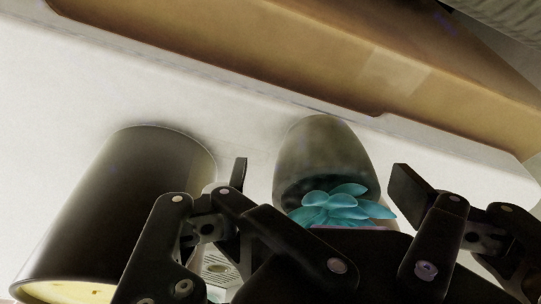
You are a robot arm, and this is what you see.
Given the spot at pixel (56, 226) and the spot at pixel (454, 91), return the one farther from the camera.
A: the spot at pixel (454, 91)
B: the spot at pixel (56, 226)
A
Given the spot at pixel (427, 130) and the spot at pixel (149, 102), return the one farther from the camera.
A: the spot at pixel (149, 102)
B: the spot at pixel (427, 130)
B
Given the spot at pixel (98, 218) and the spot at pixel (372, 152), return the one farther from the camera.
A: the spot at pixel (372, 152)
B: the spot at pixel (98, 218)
A
